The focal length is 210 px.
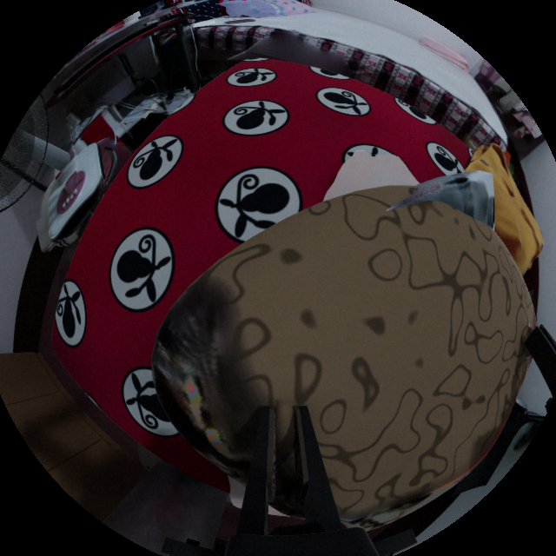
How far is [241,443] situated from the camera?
0.310 ft

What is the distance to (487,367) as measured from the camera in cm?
10.5

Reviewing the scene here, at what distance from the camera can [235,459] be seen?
93mm

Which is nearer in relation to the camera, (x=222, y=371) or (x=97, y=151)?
(x=222, y=371)

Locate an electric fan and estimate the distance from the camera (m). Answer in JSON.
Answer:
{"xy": [75, 179], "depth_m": 0.338}

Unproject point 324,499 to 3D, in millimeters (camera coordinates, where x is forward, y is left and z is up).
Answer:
(39, -15, -73)

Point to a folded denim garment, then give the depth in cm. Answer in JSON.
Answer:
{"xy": [477, 196], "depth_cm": 12.2}

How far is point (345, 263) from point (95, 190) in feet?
1.809

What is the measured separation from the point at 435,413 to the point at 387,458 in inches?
1.96

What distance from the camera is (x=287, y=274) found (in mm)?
124

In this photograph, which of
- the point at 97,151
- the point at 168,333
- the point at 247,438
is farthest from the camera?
the point at 97,151

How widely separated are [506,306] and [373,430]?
0.181 m

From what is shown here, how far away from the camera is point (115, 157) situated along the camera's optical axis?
38.5 centimetres

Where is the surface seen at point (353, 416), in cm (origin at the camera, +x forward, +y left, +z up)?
(10.4, -4.7, -8.7)

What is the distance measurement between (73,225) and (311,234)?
0.589 m

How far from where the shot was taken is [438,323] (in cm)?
11.4

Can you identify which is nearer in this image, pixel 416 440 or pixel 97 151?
pixel 416 440

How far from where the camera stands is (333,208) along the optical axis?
14.2 cm

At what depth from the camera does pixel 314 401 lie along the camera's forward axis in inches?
4.09
